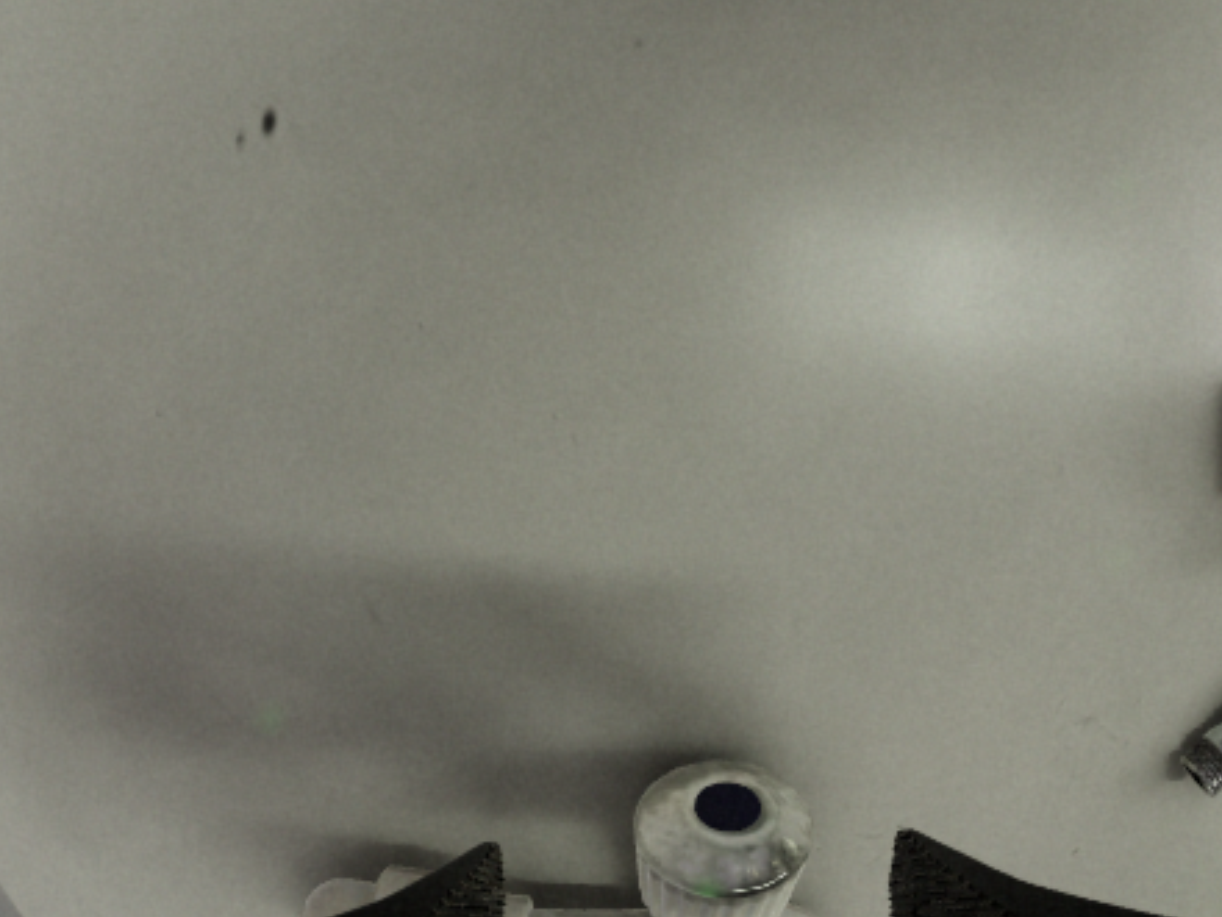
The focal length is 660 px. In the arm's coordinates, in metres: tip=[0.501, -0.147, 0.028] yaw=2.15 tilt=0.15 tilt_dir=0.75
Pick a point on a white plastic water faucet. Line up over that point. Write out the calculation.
White plastic water faucet: pixel (706, 812)
Spot straight below the gripper: (685, 712)
Error right in the picture ≈ 0.004 m
Error up in the picture ≈ -0.010 m
Picture right, in the arm's axes = (cos(yaw), sin(yaw)) = (cos(2.15), sin(2.15)) = (-0.547, 0.837)
Picture up, in the arm's axes = (-sin(yaw), cos(yaw)) = (-0.837, -0.547)
Move = error right × picture right + error up × picture up = 0.004 × (-0.547, 0.837) + (-0.010) × (-0.837, -0.547) = (0.006, 0.009) m
Target = tip + move = (0.501, -0.147) + (0.006, 0.009) = (0.507, -0.138) m
Distance to move = √(0.006² + 0.009²) = 0.011 m
Already lined up (within 0.02 m)? 0.011 < 0.02, so yes
